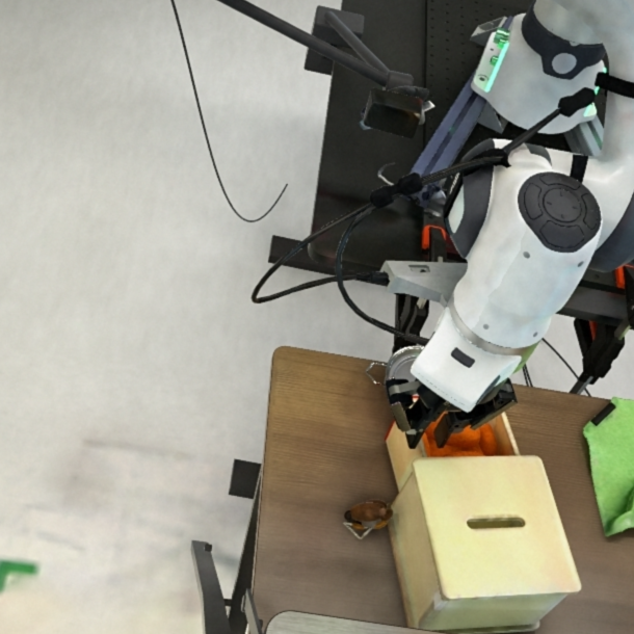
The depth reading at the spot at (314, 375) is 46.0 in.
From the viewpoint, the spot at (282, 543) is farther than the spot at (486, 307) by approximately 8.8 in.
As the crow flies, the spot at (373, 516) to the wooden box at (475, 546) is 5.0 in.
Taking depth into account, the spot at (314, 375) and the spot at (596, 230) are 19.5 in apart.
